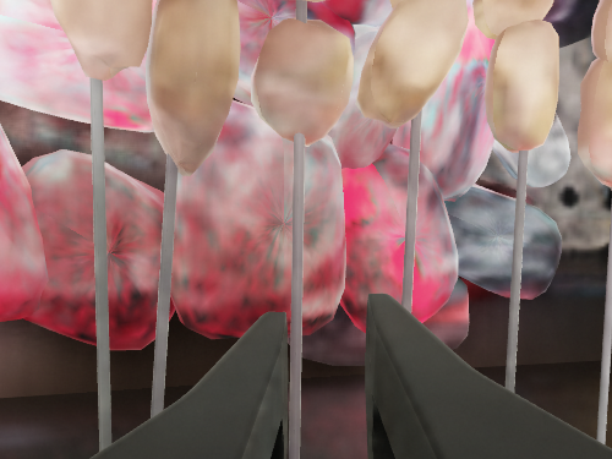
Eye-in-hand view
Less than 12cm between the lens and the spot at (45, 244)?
no
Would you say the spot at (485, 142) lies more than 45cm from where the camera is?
no
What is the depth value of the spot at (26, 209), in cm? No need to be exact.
19cm
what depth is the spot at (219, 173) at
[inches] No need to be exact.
8in
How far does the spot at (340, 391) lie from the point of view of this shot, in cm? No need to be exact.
24cm
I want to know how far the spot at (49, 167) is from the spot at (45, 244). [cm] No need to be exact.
2cm
